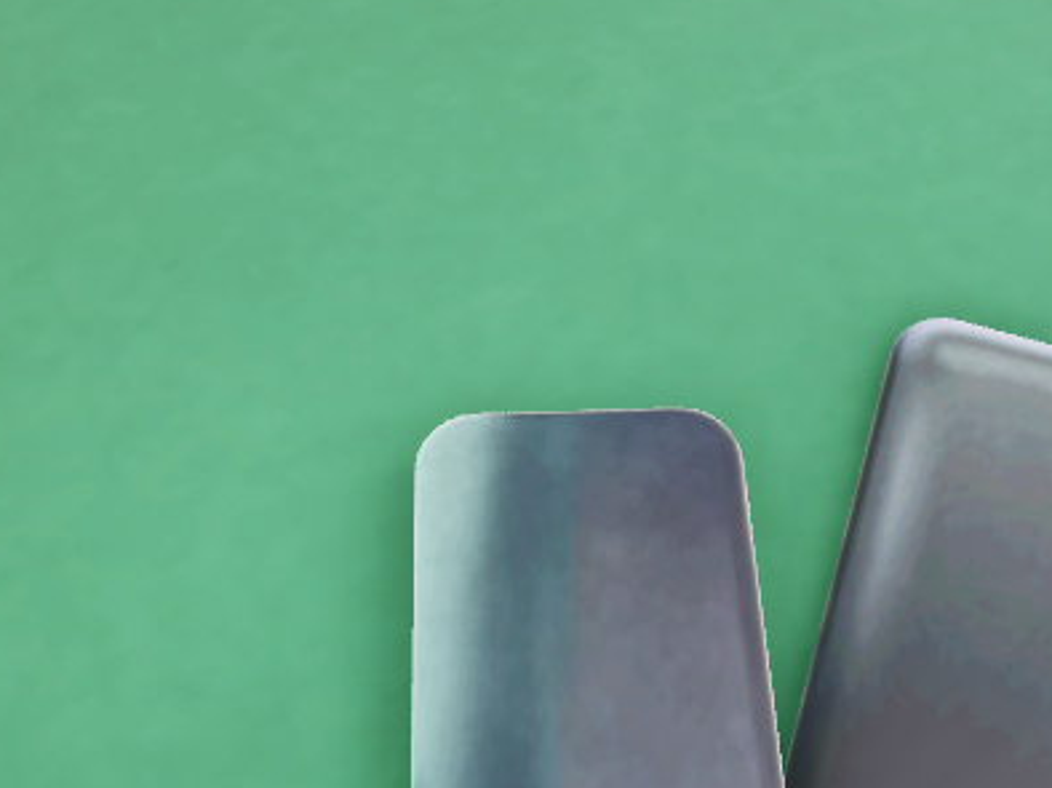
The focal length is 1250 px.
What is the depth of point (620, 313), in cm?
25.6
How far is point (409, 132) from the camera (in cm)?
27.9
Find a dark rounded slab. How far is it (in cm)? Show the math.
Position in the image: (663, 754)
Edge pixels: (411, 725), (776, 725)
Apparent size = 776 − 411 = 365 px
Physical size ≈ 5.4 cm
Depth = focal length × physical size / apparent size = 1250 × 5.4 / 365 = 18.5 cm
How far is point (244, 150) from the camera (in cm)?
27.7
